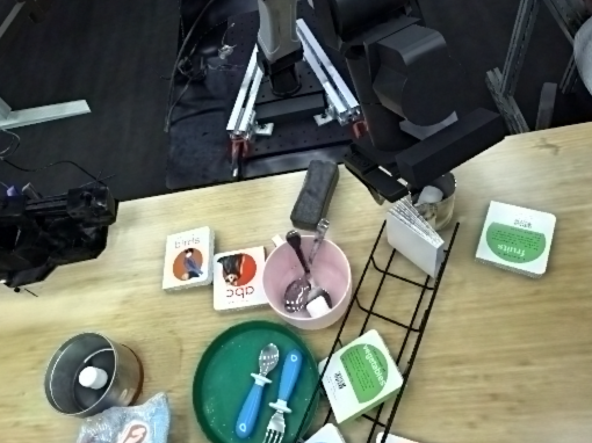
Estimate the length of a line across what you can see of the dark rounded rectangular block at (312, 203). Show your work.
Real size: about 13.0 cm
Edges: (303, 229), (328, 161)
Apparent size = sqrt((328 - 303)^2 + (229 - 161)^2) = 72 px
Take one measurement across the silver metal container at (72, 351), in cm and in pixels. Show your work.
Real size: about 11.7 cm
Edges: (82, 332), (101, 412)
Apparent size = sqrt((101 - 82)^2 + (412 - 332)^2) = 82 px
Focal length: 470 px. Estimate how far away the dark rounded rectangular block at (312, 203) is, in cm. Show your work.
Distance = focal length * real size / apparent size = 470 * 13.0 / 72 = 84.9 cm
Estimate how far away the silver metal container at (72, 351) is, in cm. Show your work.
Distance = focal length * real size / apparent size = 470 * 11.7 / 82 = 67.1 cm
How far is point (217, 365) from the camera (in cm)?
70.0
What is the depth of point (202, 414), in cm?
66.4
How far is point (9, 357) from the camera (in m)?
0.80
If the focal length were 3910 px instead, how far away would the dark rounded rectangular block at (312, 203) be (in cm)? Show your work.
Distance = focal length * real size / apparent size = 3910 * 13.0 / 72 = 706.0 cm
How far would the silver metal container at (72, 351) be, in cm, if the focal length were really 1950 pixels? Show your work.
Distance = focal length * real size / apparent size = 1950 * 11.7 / 82 = 278.2 cm
